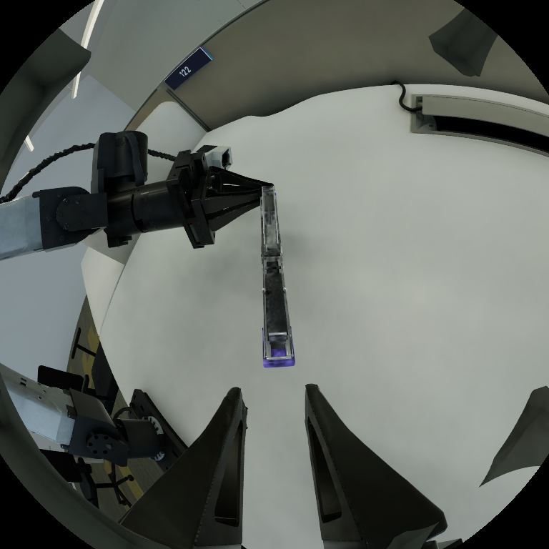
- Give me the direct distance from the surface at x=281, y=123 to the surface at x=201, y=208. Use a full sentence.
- The actual distance between the surface at x=281, y=123 and the surface at x=201, y=208 is close to 36.6 cm.
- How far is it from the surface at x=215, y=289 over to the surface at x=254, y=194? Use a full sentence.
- The 3D distance between the surface at x=215, y=289 and the surface at x=254, y=194 comes to 15.8 cm.
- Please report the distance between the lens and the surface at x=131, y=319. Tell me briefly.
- The depth of the surface at x=131, y=319 is 44.4 cm.
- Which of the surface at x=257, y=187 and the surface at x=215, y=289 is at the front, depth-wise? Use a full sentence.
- Out of the surface at x=257, y=187 and the surface at x=215, y=289, closest to the camera is the surface at x=257, y=187.
